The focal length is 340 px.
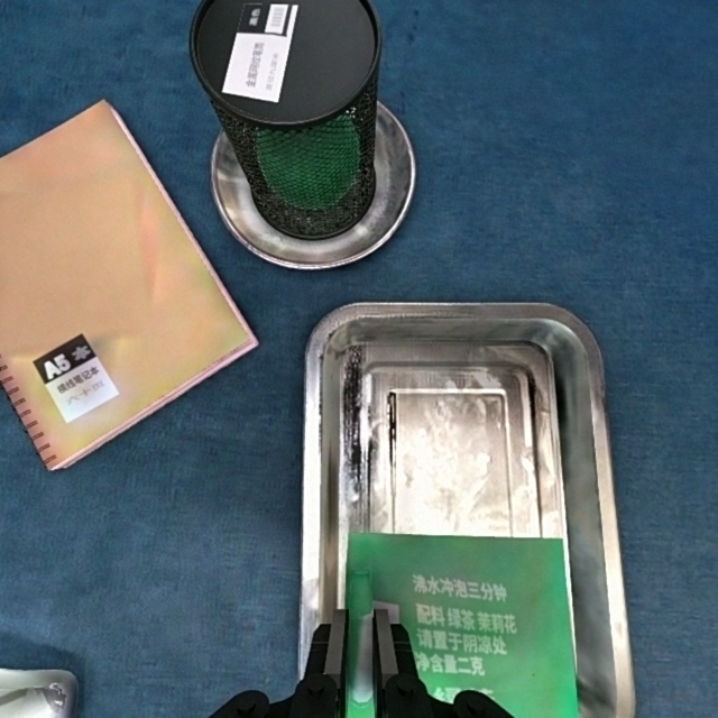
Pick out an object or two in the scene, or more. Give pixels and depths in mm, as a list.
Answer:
- mesh holder (311, 55): 146 mm
- dish (393, 202): 238 mm
- notebook (74, 223): 225 mm

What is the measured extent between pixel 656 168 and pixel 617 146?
3.2 centimetres

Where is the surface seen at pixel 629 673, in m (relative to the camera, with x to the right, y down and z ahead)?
(0.148, 0.172, 0.186)

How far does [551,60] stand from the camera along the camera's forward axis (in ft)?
0.848

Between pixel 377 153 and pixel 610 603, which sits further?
pixel 377 153

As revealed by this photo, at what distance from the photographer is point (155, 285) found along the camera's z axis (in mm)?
220

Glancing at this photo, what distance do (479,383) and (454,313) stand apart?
0.050 m

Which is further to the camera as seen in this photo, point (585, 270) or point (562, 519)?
point (585, 270)

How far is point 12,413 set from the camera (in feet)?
0.723

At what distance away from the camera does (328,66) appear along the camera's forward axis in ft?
0.478

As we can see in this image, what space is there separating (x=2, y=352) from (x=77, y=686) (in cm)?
20.3

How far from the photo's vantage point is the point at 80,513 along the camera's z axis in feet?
0.697

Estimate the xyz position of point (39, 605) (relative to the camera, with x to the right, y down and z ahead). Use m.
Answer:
(-0.192, 0.148, 0.205)

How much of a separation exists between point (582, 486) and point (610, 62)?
312 millimetres

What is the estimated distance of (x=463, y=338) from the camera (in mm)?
227

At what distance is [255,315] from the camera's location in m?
0.230

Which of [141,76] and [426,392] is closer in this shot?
[426,392]

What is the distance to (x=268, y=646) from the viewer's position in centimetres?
20.3
